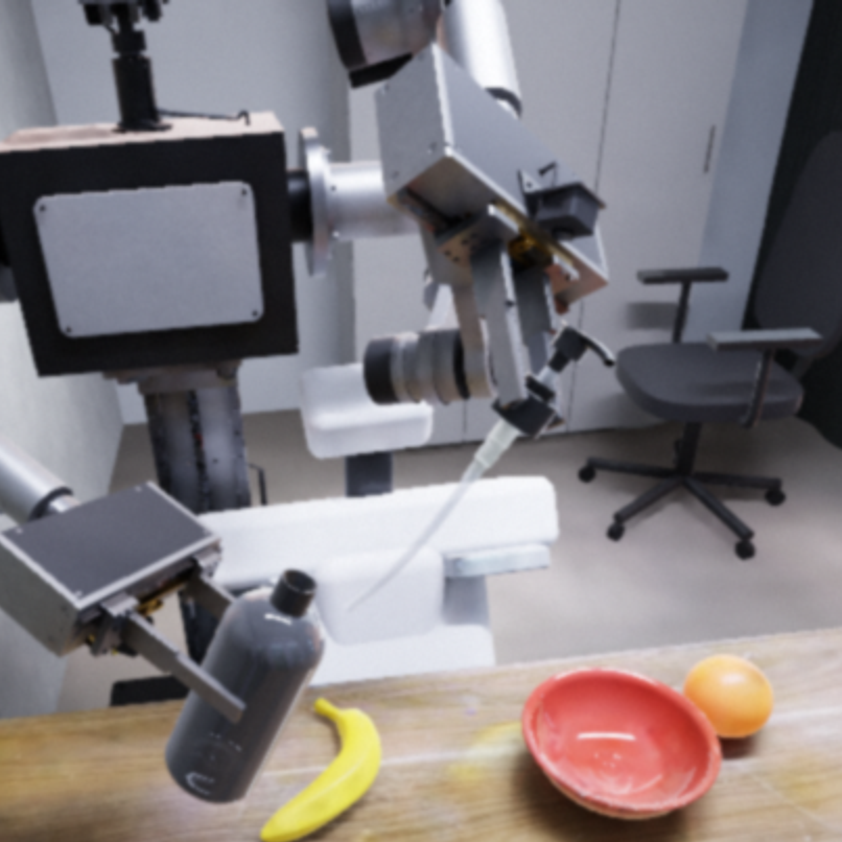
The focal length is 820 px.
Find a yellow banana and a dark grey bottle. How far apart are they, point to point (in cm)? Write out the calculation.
Yellow banana: at (364, 767), depth: about 72.6 cm
Dark grey bottle: at (255, 638), depth: about 50.3 cm
Gap in the image plane: about 17.1 cm
Depth gap = 72.6 - 50.3 = 22.3 cm
Distance = sqrt(gap in the image plane^2 + depth gap^2) = sqrt(17.1^2 + 22.3^2) = 28.1 cm
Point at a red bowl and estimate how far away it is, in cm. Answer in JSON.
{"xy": [592, 738], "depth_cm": 77.3}
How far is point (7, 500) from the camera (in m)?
0.582
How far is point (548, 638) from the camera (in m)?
2.199
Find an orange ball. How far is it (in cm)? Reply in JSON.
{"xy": [728, 700], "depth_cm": 73.8}
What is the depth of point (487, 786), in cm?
74.3
